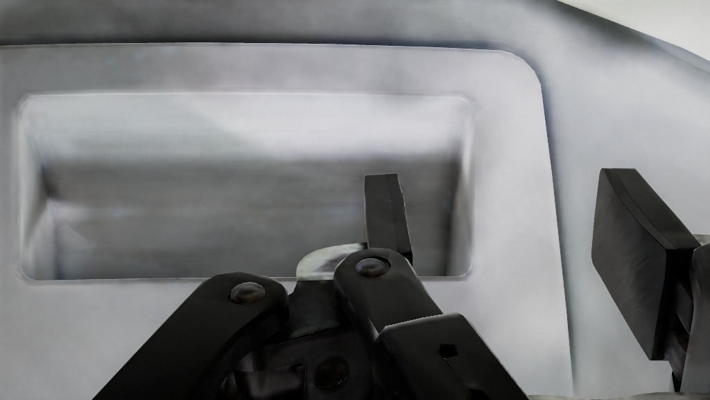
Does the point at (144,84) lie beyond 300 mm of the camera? no
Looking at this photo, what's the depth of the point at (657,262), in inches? 5.6 in
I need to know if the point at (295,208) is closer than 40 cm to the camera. yes
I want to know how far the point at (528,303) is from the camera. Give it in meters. 0.190 m
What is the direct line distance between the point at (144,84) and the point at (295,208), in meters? 0.048 m
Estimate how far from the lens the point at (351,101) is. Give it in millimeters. 201 mm
